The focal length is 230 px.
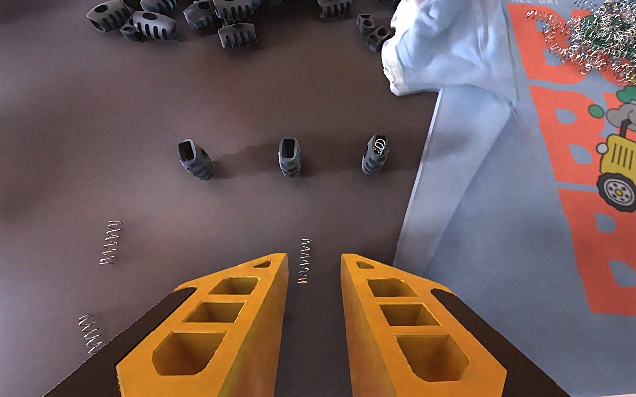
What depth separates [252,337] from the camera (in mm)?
50

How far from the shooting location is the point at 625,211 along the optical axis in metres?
0.115

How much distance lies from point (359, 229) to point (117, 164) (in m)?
0.126

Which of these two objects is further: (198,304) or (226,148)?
(226,148)

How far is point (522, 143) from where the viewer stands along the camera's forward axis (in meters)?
0.122

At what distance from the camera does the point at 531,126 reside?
128mm

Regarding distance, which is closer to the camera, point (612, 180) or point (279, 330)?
point (279, 330)

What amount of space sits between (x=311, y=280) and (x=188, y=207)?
0.068 meters

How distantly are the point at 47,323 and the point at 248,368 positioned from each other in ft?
0.368

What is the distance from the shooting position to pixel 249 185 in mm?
117

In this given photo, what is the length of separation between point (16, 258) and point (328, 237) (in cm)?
14.1

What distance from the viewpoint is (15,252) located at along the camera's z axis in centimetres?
10.5

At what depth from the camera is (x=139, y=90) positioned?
131 mm

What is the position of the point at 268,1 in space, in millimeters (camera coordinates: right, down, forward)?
(-29, -114, 135)

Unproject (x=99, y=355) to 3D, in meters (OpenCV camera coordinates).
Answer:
(-0.038, 0.027, 0.041)

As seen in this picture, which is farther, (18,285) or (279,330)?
(18,285)

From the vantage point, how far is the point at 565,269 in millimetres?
107
